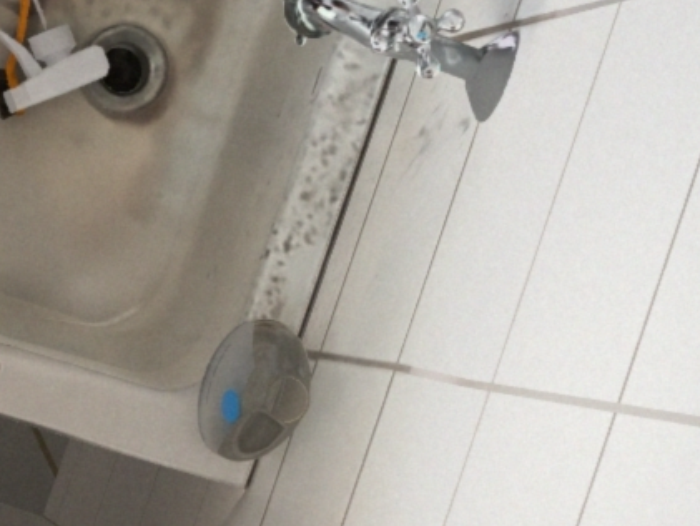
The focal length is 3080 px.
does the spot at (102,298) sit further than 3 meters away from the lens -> nope
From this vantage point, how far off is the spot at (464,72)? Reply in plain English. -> Roughly 1.71 meters from the viewpoint.
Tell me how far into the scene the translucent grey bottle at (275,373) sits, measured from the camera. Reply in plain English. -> Its depth is about 1.82 meters.
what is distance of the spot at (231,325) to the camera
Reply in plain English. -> Maybe 2.00 meters.
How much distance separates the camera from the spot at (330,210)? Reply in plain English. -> 2.00 meters.
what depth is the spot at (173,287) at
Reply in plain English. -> It's about 2.20 meters away.
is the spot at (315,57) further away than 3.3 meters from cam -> nope
